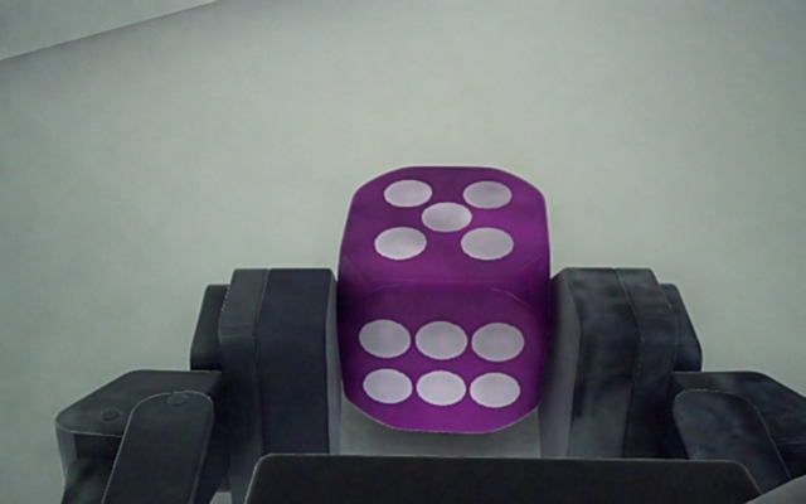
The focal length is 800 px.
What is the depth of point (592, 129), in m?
0.231
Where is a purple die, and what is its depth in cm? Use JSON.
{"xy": [455, 313], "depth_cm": 12.9}
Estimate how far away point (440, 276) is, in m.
0.126
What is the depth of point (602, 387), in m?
0.115
